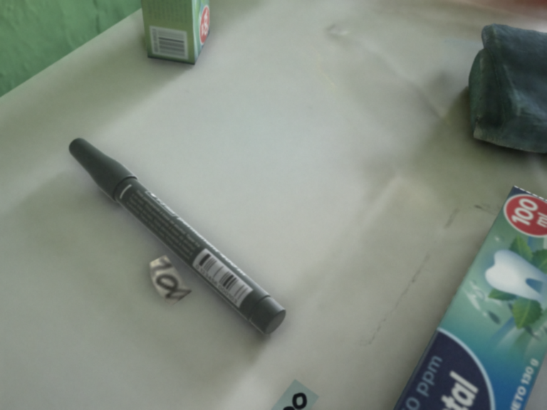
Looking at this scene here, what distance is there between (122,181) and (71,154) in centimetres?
4.1

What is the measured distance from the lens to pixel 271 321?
0.828 feet

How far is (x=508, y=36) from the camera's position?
1.198 ft

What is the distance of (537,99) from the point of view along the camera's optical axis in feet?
1.11

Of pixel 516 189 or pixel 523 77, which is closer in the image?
pixel 516 189

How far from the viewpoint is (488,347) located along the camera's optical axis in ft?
0.74

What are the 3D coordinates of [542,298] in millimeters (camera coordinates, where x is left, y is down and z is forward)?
(-110, 38, 242)

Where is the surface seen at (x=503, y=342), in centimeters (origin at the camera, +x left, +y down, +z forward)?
(-8.9, 5.3, 22.8)

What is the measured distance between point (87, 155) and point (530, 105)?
9.67 inches

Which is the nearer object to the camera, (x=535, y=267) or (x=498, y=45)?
(x=535, y=267)

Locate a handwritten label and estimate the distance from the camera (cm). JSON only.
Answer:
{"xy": [159, 268], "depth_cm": 27.6}

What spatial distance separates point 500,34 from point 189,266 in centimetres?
24.0

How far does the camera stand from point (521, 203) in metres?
0.28

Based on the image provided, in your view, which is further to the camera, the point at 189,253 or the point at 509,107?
the point at 509,107

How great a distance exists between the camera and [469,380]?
0.713 ft

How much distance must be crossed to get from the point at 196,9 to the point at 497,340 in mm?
260

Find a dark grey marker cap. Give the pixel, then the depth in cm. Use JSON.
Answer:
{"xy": [108, 168], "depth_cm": 30.1}

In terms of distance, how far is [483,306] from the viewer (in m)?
0.24

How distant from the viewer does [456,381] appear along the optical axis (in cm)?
21.7
